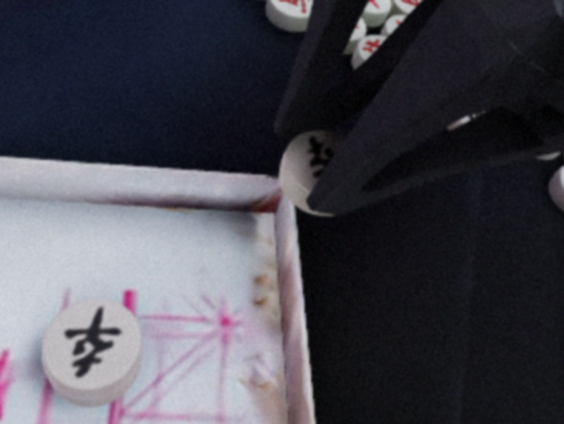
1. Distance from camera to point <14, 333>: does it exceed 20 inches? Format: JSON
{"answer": false}
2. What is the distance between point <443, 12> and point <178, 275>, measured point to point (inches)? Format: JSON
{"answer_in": 5.3}
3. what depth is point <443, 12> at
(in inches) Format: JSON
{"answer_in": 4.6}
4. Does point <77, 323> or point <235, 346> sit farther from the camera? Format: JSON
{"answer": "point <235, 346>"}
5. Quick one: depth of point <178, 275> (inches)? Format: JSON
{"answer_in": 8.6}
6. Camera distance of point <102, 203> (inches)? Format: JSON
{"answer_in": 9.0}
